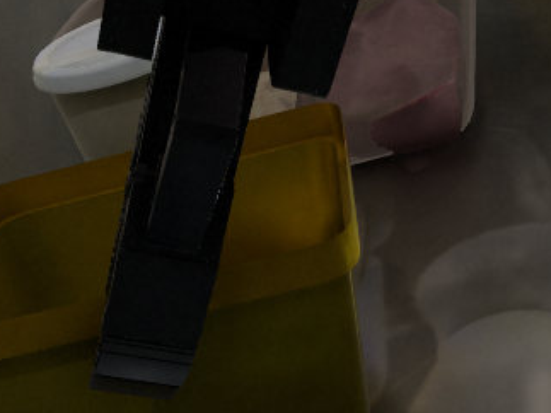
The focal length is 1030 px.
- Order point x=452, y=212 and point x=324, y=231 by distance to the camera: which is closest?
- Point x=324, y=231.
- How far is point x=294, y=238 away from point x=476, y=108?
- Roughly 9.2 inches.
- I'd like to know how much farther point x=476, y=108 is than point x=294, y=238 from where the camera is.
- Roughly 7.5 inches.
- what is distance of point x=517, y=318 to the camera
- Roughly 17.0 inches.
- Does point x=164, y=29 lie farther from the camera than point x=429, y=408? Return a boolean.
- False
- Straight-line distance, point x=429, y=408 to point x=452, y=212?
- Roughly 5.9 inches.
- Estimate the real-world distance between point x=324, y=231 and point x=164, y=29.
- Roughly 7.3 inches.
